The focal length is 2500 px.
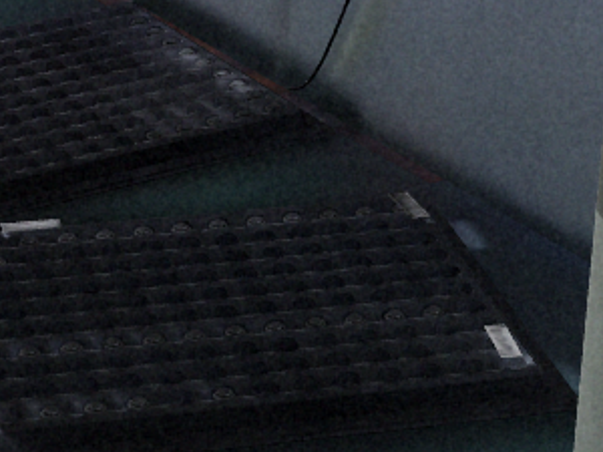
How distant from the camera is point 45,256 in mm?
1220

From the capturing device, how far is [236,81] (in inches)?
55.86

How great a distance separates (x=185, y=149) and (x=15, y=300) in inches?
7.69

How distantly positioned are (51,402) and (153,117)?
0.32 m

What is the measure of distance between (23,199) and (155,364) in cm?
20.2

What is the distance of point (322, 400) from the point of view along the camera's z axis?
1104 millimetres

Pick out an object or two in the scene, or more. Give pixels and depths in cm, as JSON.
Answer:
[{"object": "black tray", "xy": [25, 135], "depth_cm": 135.4}]

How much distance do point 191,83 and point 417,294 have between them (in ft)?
0.88

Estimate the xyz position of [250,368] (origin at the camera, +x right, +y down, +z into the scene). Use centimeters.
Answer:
(-2.3, 6.5, 113.1)

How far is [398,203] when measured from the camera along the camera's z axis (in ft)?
4.20

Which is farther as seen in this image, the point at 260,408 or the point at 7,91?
the point at 7,91

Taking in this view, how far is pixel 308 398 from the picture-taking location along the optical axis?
1.10 m

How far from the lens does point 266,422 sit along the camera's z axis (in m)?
1.10

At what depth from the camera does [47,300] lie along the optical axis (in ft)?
3.86

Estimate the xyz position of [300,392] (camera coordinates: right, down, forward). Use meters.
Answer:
(0.000, 0.074, 1.107)

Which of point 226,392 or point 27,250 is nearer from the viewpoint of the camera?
point 226,392

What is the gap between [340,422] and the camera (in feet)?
3.62

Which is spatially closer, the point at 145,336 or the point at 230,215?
the point at 145,336
